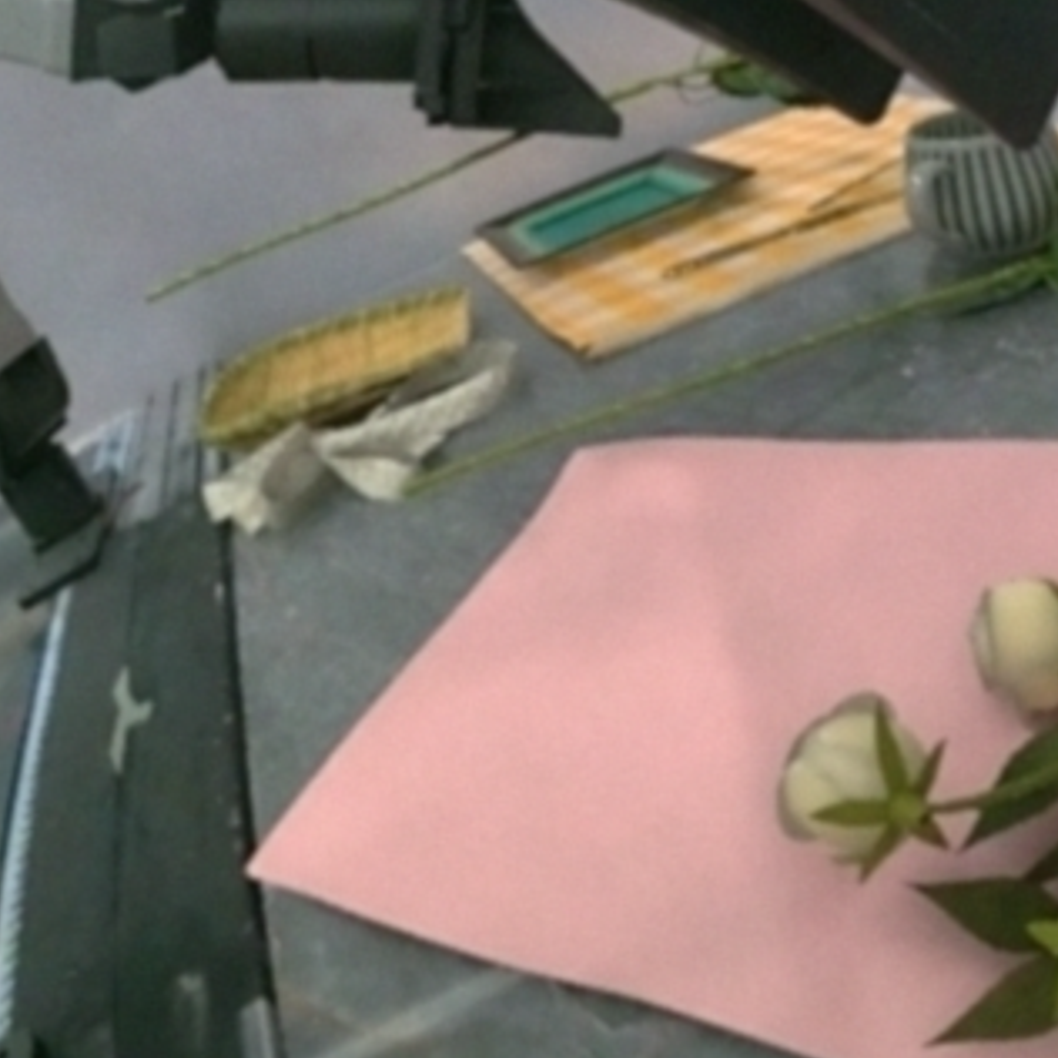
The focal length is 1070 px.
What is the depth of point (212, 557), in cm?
60.9
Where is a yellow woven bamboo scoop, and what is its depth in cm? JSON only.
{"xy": [343, 363], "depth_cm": 78.2}
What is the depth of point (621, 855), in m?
0.314
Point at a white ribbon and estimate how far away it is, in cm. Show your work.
Position in the image: (282, 473)
Opposite edges: (235, 515), (522, 381)
Span in pixels = √((522 - 235)² + (515 - 381)²) = 317 px
Actual span ≈ 19.1 cm
Distance from the camera = focal length × actual span / span in pixels = 1070 × 19.1 / 317 = 64.5 cm
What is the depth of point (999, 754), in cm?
29.1
